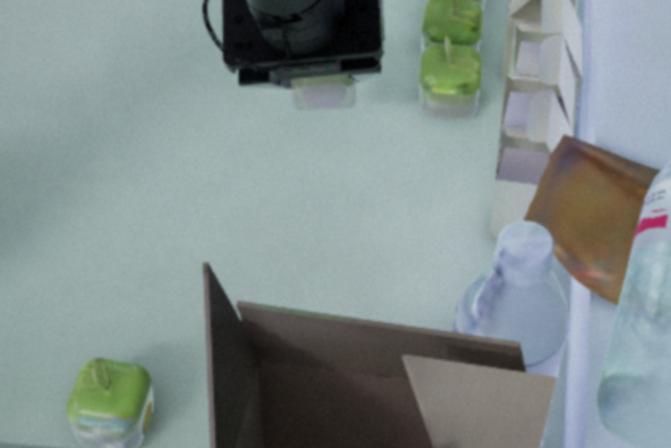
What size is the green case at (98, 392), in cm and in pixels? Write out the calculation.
Actual size ≈ 4.6 cm
Opposite edges: (72, 387), (145, 401)
Size in pixels = √((145 - 72)² + (401 - 387)²) = 74 px
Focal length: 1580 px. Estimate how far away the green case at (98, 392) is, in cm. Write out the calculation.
Depth = focal length · actual size / size in pixels = 1580 · 4.6 / 74 = 98.2 cm
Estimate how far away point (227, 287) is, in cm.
108.1
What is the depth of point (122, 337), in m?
1.049
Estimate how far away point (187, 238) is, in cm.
110.6
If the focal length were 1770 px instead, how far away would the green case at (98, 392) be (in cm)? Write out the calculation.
Depth = focal length · actual size / size in pixels = 1770 · 4.6 / 74 = 110.0 cm
